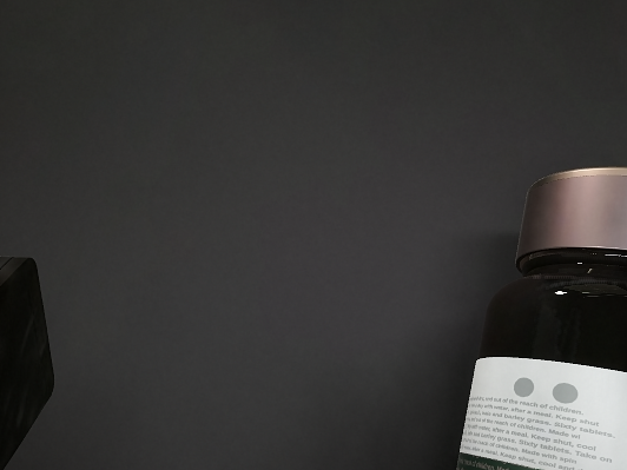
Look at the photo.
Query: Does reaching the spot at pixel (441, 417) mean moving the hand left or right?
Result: Right.
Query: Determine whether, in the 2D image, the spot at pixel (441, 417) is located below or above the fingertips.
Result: Below.
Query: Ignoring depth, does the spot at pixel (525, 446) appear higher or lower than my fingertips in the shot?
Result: Lower.
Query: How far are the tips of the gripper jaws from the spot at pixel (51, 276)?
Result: About 0.125 m.
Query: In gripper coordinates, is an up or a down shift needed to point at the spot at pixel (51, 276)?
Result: Down.
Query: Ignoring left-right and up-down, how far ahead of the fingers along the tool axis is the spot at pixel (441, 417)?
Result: About 0.061 m.
